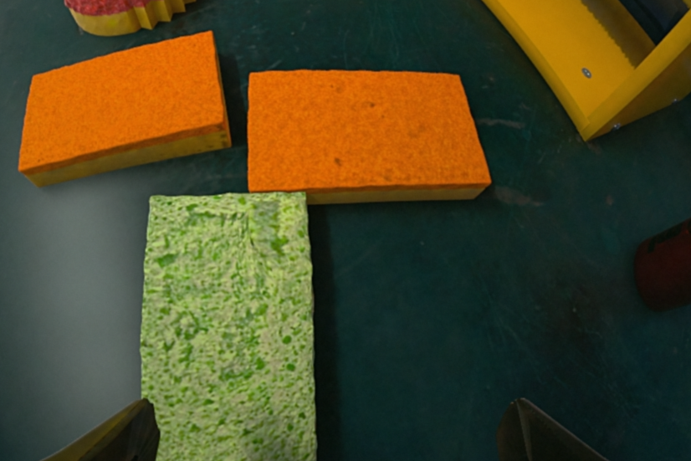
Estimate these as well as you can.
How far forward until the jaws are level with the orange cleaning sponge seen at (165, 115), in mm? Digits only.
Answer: 116
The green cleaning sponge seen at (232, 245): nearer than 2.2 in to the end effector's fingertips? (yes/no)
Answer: no
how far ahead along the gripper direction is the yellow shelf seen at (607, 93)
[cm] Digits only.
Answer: 18.1
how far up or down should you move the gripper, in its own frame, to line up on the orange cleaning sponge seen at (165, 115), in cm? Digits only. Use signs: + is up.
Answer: 6.5
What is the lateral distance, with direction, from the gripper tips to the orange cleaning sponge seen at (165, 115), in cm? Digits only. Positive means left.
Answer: 7.9
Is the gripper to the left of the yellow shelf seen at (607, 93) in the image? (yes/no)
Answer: yes
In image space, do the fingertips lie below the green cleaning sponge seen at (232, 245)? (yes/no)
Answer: yes
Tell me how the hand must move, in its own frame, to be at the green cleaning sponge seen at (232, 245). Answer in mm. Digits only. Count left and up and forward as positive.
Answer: (39, 16, 78)
